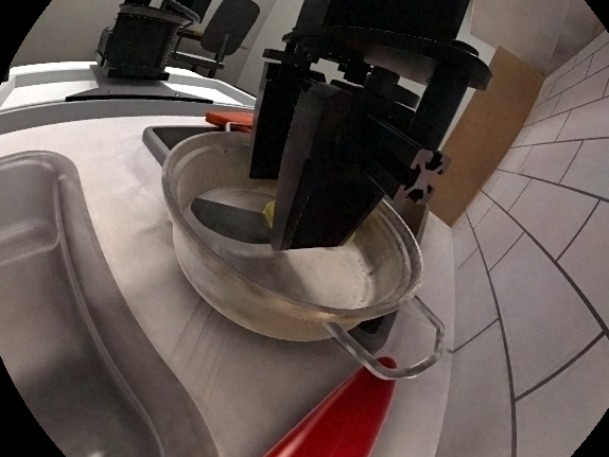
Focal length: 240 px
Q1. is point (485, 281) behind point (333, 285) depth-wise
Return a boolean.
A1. true

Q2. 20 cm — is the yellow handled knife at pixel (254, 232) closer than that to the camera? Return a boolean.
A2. true

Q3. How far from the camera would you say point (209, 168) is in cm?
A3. 9.4

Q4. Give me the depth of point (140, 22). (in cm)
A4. 14.5

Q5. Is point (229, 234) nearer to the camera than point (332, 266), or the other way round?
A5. point (229, 234)

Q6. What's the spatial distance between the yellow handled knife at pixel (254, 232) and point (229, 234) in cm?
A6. 1.0

